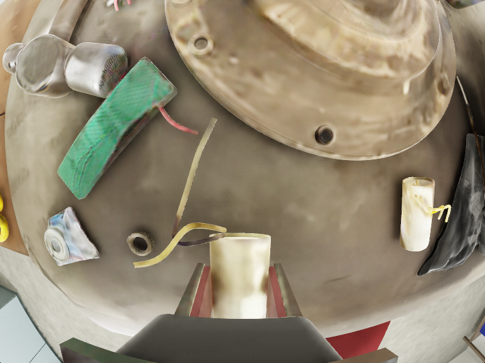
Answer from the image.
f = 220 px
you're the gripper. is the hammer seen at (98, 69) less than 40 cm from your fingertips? Yes.
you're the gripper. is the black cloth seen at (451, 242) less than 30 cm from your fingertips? Yes.
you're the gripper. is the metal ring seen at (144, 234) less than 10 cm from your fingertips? Yes.
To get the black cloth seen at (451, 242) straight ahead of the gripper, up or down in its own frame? Down.
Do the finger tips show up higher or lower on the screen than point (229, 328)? Higher.
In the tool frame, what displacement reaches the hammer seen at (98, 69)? Left 8.1 cm, then up 11.6 cm, then forward 1.4 cm.
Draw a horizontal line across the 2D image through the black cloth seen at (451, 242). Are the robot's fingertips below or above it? Below.
